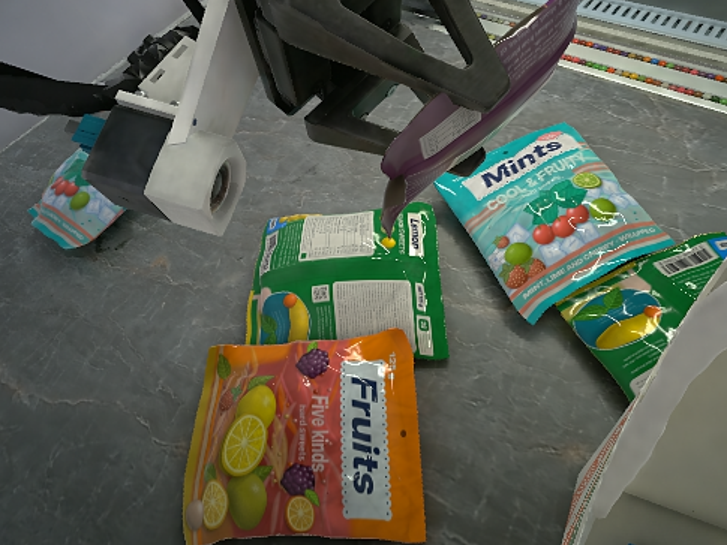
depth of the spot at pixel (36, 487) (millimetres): 425
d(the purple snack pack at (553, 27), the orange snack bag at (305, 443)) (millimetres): 280
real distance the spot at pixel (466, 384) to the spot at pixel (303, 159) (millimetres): 286
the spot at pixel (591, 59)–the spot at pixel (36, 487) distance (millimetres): 621
